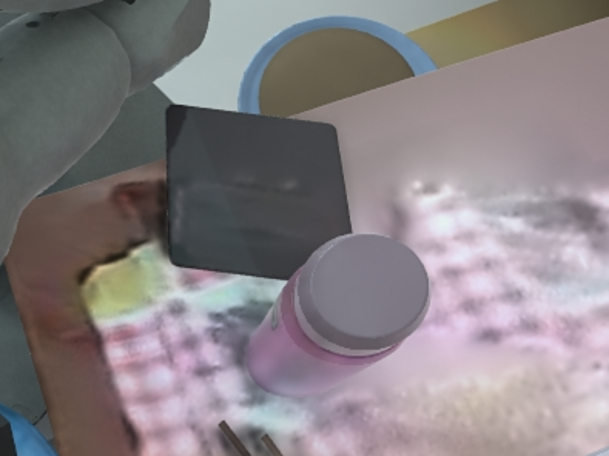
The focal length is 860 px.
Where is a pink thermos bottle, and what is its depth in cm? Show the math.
Pixel: (273, 350)
Edge pixels: (266, 315), (351, 377)
Apparent size = sqrt((351 - 266)^2 + (377 - 315)^2) = 105 px
Actual size ≈ 6.7 cm
Depth = focal length * actual size / apparent size = 860 * 6.7 / 105 = 54.9 cm
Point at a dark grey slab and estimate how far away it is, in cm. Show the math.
Pixel: (265, 196)
Edge pixels: (166, 184), (348, 207)
Apparent size = sqrt((348 - 166)^2 + (207 - 184)^2) = 183 px
Actual size ≈ 15.7 cm
Depth = focal length * actual size / apparent size = 860 * 15.7 / 183 = 73.8 cm
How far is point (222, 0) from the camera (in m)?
1.738
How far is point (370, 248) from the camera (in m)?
0.454
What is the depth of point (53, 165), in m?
0.563
